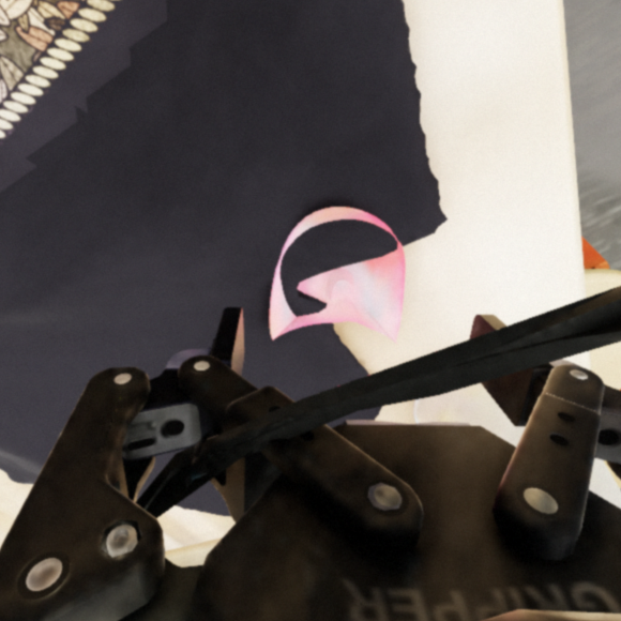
Query: Aligning with point <1, 6>. Lateral correction? Vertical correction? Measure in mm.
Result: 127 to the left, then 111 up
Query: From the wrist camera, does point <171, 2> show up left or right of the gripper?
Result: left
Query: How far should the hand move laterally to line up with point <498, 106>? Measure in mm.
Result: 65 to the right
Query: up/down in my cam frame to face point <498, 106>
Result: up
Query: My hand camera: how far up or down to point <171, 2> from my aim? Measure in mm.
Result: 112 up
Query: Along the approach axis only, how far from the fingertips to point <1, 6>? Measure in mm. Digits only.
Result: 23
